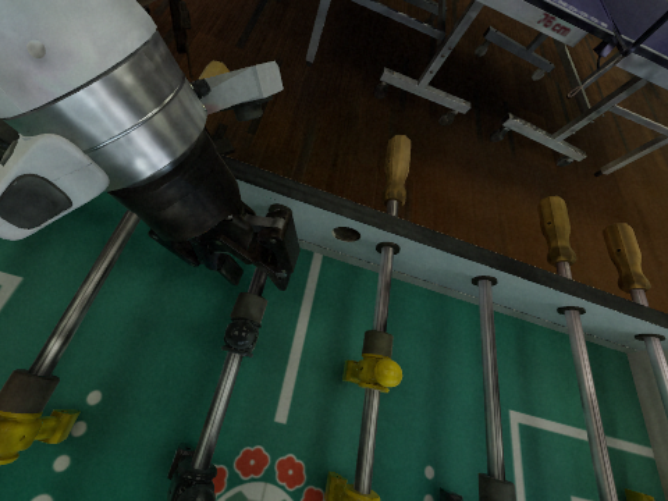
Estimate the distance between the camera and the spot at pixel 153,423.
27.9 centimeters
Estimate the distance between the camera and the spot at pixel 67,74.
10.0 centimeters
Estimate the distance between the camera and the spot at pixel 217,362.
32.3 centimeters
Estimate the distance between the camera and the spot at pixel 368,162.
159.3 centimeters
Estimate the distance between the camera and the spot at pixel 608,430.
48.8 centimeters
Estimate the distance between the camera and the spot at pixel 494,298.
46.8 centimeters
